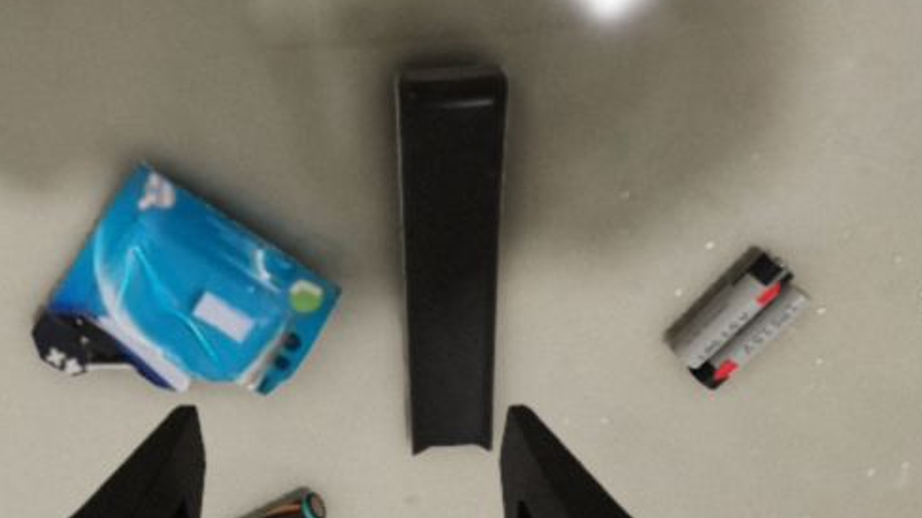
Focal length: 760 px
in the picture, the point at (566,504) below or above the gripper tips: below
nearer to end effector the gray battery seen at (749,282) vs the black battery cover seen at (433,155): black battery cover
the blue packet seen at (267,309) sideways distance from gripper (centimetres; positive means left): +3.2
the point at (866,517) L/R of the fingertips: right
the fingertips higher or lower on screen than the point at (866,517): higher
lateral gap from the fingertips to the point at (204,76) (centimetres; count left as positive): +4.9
